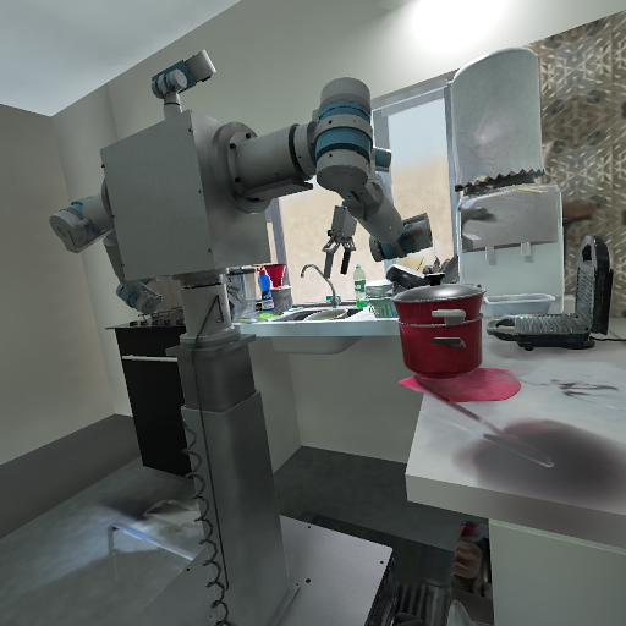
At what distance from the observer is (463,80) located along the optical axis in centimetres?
121.6

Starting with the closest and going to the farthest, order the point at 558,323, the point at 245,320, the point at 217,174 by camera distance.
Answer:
the point at 217,174
the point at 558,323
the point at 245,320

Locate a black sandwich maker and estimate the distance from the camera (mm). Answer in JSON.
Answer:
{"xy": [593, 313], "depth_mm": 720}

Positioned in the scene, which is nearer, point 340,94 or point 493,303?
point 340,94

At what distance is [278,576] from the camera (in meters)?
0.89

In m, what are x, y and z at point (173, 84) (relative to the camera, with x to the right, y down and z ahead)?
(-0.284, -0.462, 0.720)

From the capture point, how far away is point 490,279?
3.894 feet

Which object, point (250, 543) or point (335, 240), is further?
point (335, 240)

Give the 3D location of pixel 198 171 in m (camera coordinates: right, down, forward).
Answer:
(-0.202, -0.250, 0.628)

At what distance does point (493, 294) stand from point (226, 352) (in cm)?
91.1

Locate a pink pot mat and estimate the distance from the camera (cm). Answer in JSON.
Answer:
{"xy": [468, 388], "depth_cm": 63.7}

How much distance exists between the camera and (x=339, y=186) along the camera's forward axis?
597 mm

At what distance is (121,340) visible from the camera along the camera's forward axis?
80.82 inches

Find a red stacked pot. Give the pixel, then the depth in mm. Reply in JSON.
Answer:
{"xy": [456, 351], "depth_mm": 663}

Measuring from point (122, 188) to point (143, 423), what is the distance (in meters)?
1.75

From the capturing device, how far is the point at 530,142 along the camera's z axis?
1.17 metres

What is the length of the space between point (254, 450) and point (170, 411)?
1.32 metres

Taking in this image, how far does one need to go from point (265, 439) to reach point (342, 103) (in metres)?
0.73

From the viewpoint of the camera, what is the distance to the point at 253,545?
0.81 metres

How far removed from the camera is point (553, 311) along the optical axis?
114.7 cm
